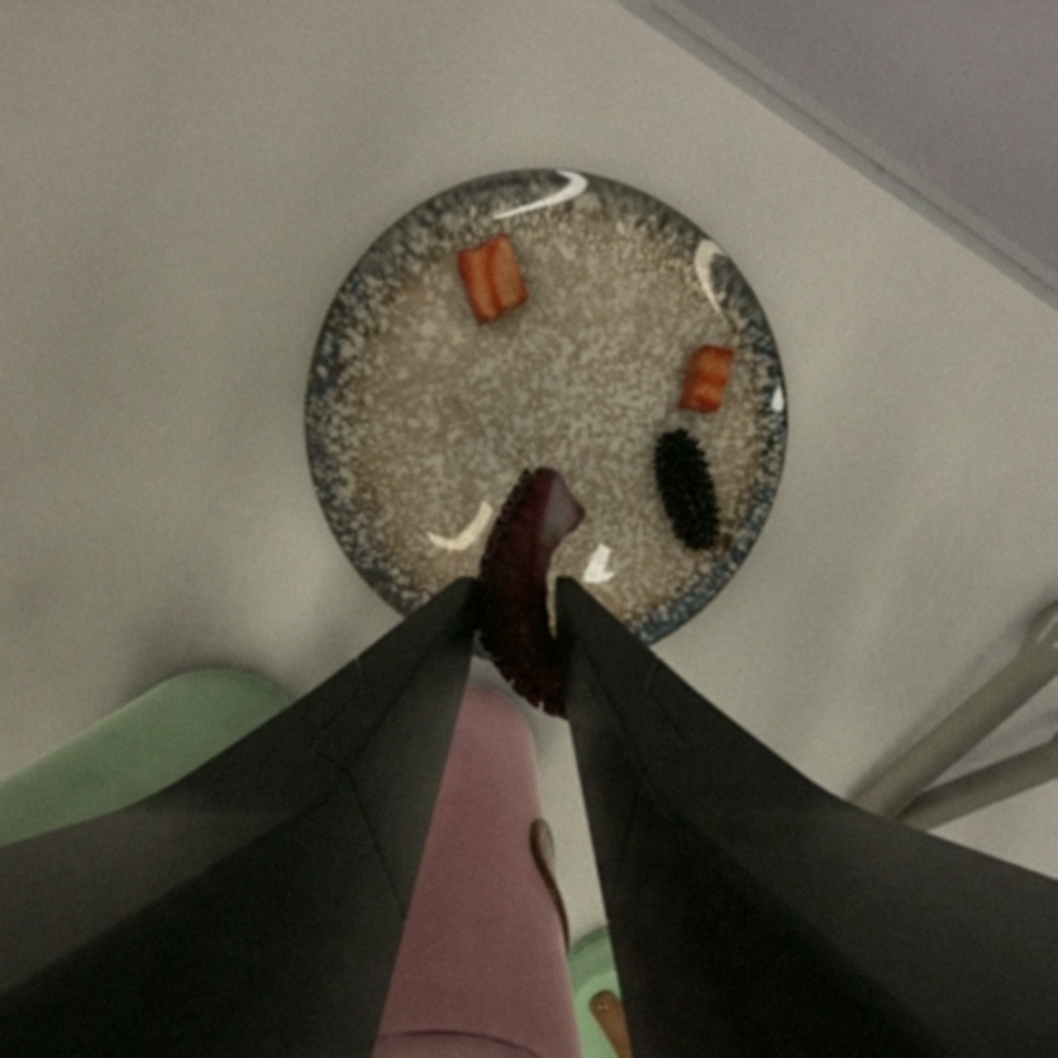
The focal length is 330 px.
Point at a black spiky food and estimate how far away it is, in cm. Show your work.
Position in the image: (701, 505)
Opposite edges: (671, 431), (704, 550)
Size in pixels = sqrt((704 - 671)^2 + (550 - 431)^2) = 123 px
Physical size ≈ 7.5 cm
Depth = focal length * physical size / size in pixels = 330 * 7.5 / 123 = 20.1 cm
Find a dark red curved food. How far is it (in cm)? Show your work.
Position in the image: (519, 640)
Opposite edges: (517, 695), (538, 466)
Size in pixels = sqrt((538 - 517)^2 + (695 - 466)^2) = 230 px
Physical size ≈ 5.5 cm
Depth = focal length * physical size / size in pixels = 330 * 5.5 / 230 = 7.9 cm
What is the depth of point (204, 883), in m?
0.02
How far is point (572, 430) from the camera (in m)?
0.20
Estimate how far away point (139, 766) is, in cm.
13.9
